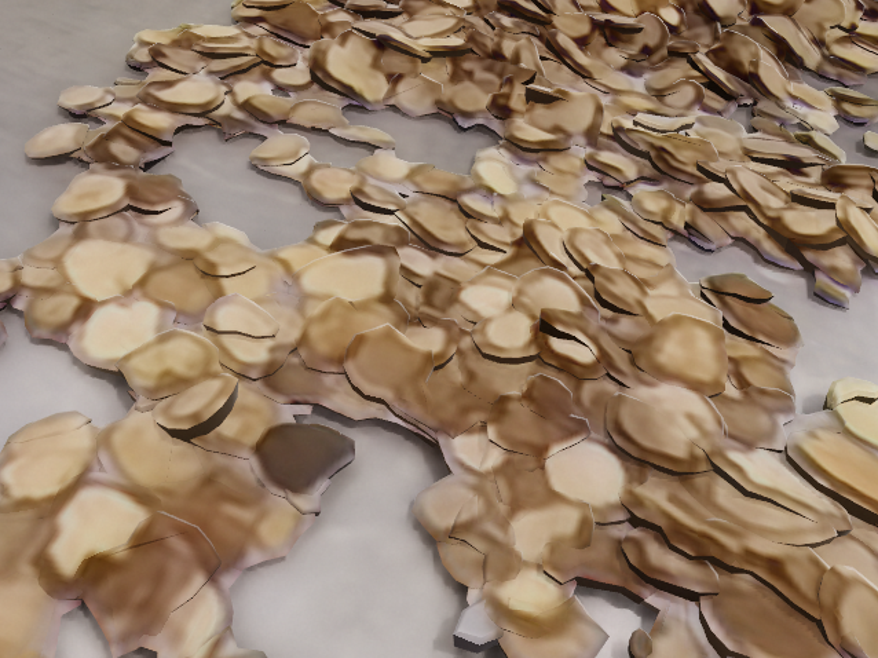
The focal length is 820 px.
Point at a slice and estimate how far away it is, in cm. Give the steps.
Pixel: (90, 99)
Endpoints: (59, 97), (114, 100)
Apparent size = sqrt((114 - 59)**2 + (100 - 97)**2) = 55 px
Physical size ~ 1.4 cm
Distance from the camera = focal length * physical size / apparent size = 820 * 1.4 / 55 = 20.9 cm
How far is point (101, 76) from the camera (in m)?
0.224
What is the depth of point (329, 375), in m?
0.153
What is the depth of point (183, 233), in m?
0.175
